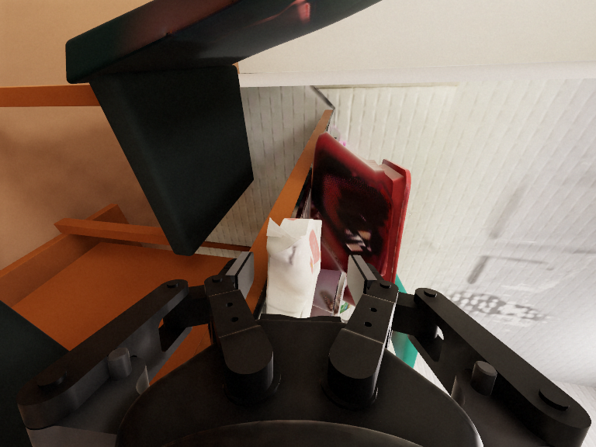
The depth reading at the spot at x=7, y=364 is 10.5 in.
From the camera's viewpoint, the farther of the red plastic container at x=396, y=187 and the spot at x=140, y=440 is the red plastic container at x=396, y=187.
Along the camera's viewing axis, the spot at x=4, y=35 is 21.4 in out.
